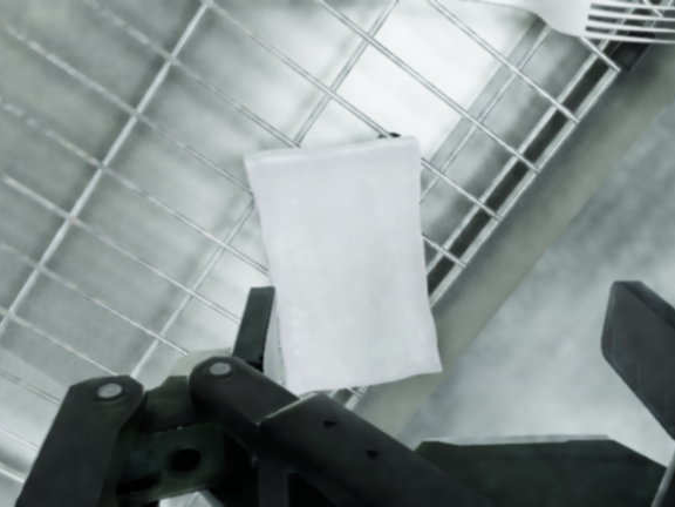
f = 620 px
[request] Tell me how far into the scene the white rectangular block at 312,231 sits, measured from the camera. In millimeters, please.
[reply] 257 mm
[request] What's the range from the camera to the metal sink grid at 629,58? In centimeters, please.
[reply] 26.9 cm
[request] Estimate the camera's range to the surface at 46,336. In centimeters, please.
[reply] 27.9 cm
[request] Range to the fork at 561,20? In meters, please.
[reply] 0.259 m
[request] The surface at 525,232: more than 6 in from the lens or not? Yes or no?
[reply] yes
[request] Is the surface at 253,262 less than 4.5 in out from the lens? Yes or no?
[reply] no
